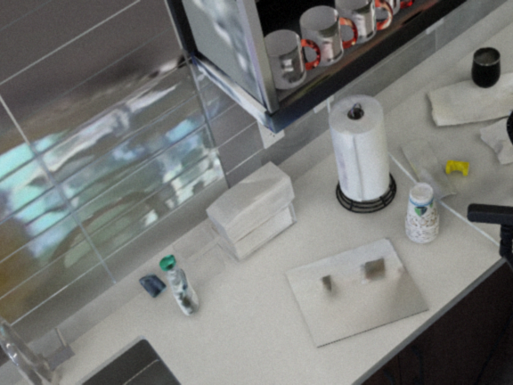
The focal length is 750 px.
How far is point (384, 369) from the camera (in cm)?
193.9
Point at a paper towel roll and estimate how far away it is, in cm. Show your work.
Position in the image: (352, 143)
Opposite edges: (334, 151), (386, 144)
Span in pixels = sqrt((386 - 334)**2 + (151 - 144)**2) = 52 px
Physical span ~ 13.9 cm
Depth = focal length * physical span / span in pixels = 750 * 13.9 / 52 = 200.5 cm
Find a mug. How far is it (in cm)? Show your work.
Position in the image: (328, 20)
Opposite edges: (314, 7), (342, 55)
Span in pixels = sqrt((342 - 314)**2 + (55 - 7)**2) = 56 px
Physical span ~ 11.6 cm
Depth = focal length * physical span / span in pixels = 750 * 11.6 / 56 = 155.4 cm
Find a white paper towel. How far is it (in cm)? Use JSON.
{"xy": [444, 102], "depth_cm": 234.3}
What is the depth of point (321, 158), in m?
2.29
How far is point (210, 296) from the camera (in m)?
2.07
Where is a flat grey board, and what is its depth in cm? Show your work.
Position in the image: (342, 289)
Opposite edges: (301, 309), (408, 273)
Span in pixels = sqrt((408 - 301)**2 + (309 - 273)**2) = 113 px
Physical span ~ 30.1 cm
Depth = focal length * physical span / span in pixels = 750 * 30.1 / 113 = 199.8 cm
